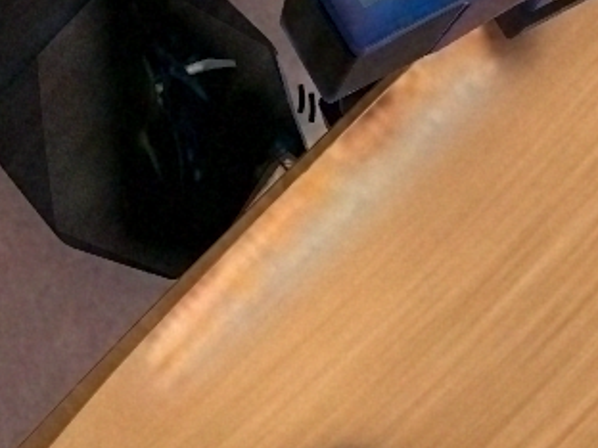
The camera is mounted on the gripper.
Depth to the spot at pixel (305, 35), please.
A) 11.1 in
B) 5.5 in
B)
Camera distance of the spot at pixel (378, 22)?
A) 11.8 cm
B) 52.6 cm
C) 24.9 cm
A)
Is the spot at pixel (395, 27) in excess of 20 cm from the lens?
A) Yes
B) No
B)
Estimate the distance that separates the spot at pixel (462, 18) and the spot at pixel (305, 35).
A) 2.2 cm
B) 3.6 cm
B)
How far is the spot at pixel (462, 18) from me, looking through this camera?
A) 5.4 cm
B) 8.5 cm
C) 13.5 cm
C)
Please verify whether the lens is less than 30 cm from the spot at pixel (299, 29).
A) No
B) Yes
B)
